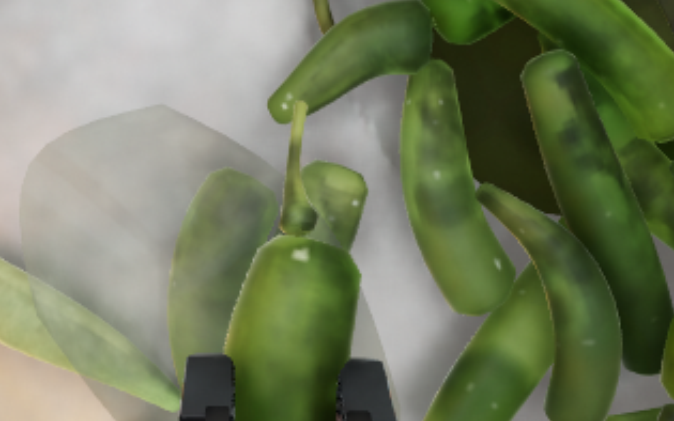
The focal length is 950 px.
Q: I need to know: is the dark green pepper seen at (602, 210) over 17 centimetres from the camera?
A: Yes.
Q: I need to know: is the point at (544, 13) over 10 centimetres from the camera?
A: Yes.
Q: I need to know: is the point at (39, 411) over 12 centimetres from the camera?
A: Yes.
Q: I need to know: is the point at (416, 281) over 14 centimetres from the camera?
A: Yes.
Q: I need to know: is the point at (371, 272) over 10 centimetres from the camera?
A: Yes.
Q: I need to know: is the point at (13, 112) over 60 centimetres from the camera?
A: No.
